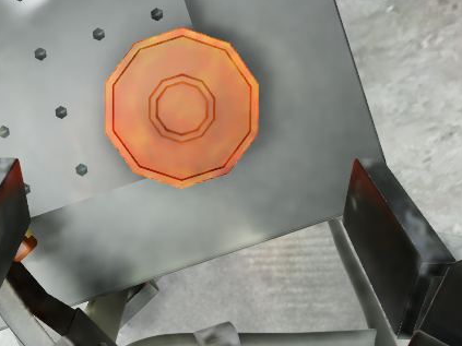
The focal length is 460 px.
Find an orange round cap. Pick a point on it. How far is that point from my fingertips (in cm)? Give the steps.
Where the fingertips would meet: at (186, 163), depth ~ 13.4 cm
Orange round cap: at (196, 136), depth ~ 18.3 cm
Ahead = object depth - fingertip depth = 18.3 - 13.4 = 4.9 cm
Right of the fingertips ~ 0.4 cm
Down from the fingertips ~ -0.7 cm
Total distance = sqrt(ahead**2 + right**2 + down**2) = sqrt(4.9**2 + 0.4**2 + (-0.7)**2) = 5.0 cm
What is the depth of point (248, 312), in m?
0.970
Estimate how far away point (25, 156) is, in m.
0.192
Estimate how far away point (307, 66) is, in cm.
20.3
